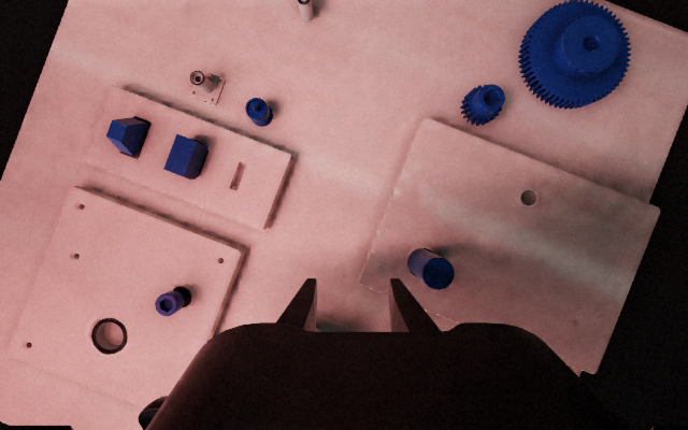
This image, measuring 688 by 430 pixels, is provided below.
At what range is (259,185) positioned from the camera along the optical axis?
0.209 m

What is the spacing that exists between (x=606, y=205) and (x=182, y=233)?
252 millimetres

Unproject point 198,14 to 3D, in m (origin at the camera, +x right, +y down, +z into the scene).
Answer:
(-0.091, -0.125, 0.217)

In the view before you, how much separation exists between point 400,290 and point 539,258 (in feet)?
0.369

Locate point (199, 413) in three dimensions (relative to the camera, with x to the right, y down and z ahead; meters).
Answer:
(-0.012, 0.016, 0.029)

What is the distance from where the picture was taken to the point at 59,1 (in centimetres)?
22.4

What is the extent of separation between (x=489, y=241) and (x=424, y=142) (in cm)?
7.0

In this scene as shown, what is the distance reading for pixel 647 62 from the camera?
21.7 centimetres

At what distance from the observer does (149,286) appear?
0.210 meters

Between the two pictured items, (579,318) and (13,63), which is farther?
(13,63)

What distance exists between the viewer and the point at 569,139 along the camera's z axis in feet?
0.713

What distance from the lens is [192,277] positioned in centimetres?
21.0

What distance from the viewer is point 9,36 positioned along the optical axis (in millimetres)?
225

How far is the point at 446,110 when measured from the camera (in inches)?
8.56

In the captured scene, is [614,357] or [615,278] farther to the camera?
[614,357]

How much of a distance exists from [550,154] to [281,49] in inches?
7.12
